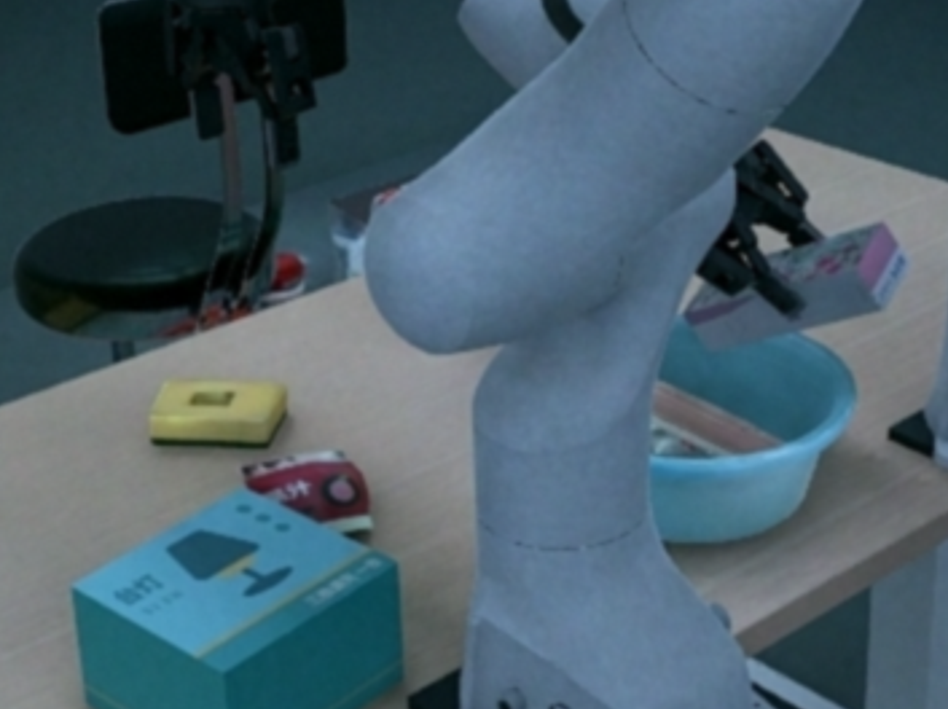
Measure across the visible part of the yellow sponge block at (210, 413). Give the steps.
Physical size ≈ 10.9 cm
Opposite edges: (151, 413), (286, 413)
Apparent size = 286 - 151 = 135 px
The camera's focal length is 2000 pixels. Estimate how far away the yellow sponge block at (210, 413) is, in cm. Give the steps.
Distance = focal length * physical size / apparent size = 2000 * 10.9 / 135 = 161.5 cm
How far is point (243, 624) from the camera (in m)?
1.236
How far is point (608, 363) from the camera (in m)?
1.201
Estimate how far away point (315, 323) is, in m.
1.833
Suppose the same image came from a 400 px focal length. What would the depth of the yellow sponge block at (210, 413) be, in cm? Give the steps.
Distance = focal length * physical size / apparent size = 400 * 10.9 / 135 = 32.3 cm
